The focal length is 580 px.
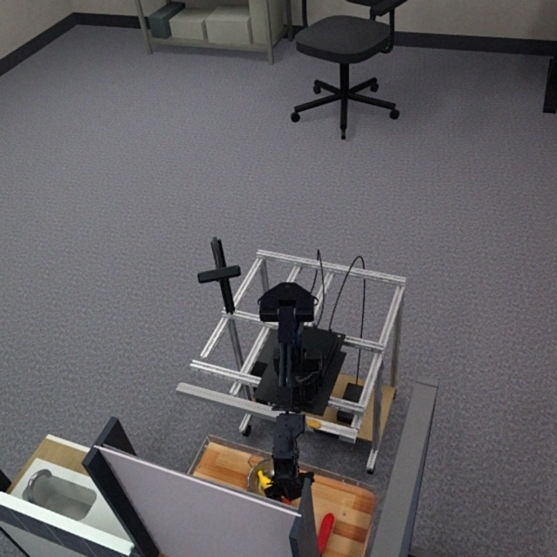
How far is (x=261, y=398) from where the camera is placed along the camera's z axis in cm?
141.9

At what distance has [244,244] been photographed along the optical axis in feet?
9.069

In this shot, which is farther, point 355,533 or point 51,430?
point 51,430

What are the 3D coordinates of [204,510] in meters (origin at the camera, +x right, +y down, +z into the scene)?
(-0.114, 0.361, 0.910)

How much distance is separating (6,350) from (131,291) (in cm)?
55.9

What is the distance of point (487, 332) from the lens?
89.19 inches

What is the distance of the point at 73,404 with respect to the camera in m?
2.192

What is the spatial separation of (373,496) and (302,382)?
0.279m

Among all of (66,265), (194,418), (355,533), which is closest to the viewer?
(355,533)

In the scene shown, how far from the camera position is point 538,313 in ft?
7.574

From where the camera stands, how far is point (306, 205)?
9.642 feet

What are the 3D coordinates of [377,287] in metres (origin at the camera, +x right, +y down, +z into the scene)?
(0.421, 0.039, 2.488)

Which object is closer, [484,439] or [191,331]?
[484,439]

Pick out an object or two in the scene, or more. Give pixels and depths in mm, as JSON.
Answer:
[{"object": "red handled fork", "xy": [324, 538], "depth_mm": 1155}]

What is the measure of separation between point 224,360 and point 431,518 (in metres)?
0.933

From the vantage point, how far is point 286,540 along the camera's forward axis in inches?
34.29

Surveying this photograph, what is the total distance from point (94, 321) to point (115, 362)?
0.265 m

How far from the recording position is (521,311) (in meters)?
2.325
